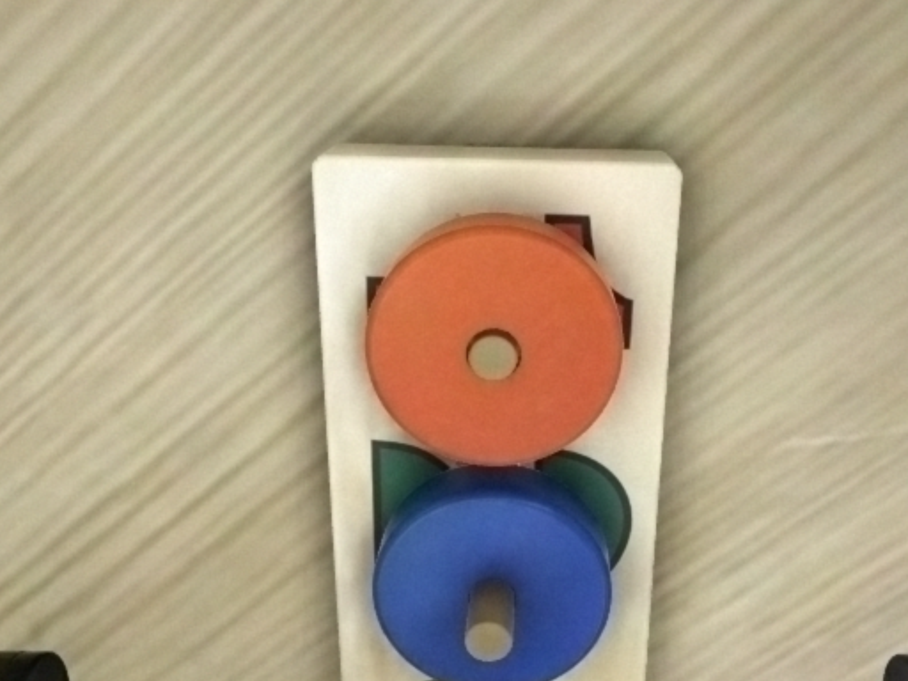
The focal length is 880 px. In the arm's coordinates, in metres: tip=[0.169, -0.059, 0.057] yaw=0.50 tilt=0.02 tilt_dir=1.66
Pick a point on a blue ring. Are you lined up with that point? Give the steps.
Blue ring: pixel (518, 529)
Going straight down, the gripper lands at: (505, 412)
Gap right in the image ≈ 0.002 m
Gap up in the image ≈ -0.019 m
Image right, in the arm's axes = (cos(yaw), sin(yaw)) = (cos(0.50), sin(0.50)) = (0.878, 0.479)
Image up, in the arm's axes = (-sin(yaw), cos(yaw)) = (-0.479, 0.878)
Move = gap right × image right + gap up × image up = 0.002 × (0.878, 0.479) + (-0.019) × (-0.479, 0.878) = (0.011, -0.016) m
New position = tip + move = (0.169, -0.059) + (0.011, -0.016) = (0.180, -0.075) m
Distance to move = √(0.011² + (-0.016)²) = 0.019 m
Lined up (within 0.02 m)? 0.019 < 0.02, so yes
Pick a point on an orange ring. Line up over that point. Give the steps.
Orange ring: pixel (444, 313)
Going straight down, the gripper lands at: (505, 412)
Gap right in the image ≈ -0.008 m
Gap up in the image ≈ 0.015 m
Image right, in the arm's axes = (cos(yaw), sin(yaw)) = (cos(0.50), sin(0.50)) = (0.878, 0.479)
Image up, in the arm's axes = (-sin(yaw), cos(yaw)) = (-0.479, 0.878)
Move = gap right × image right + gap up × image up = -0.008 × (0.878, 0.479) + 0.015 × (-0.479, 0.878) = (-0.014, 0.009) m
New position = tip + move = (0.169, -0.059) + (-0.014, 0.009) = (0.155, -0.050) m
Distance to move = √((-0.014)² + 0.009²) = 0.017 m
Lined up before moving (within 0.02 m)? 0.017 < 0.02, so yes
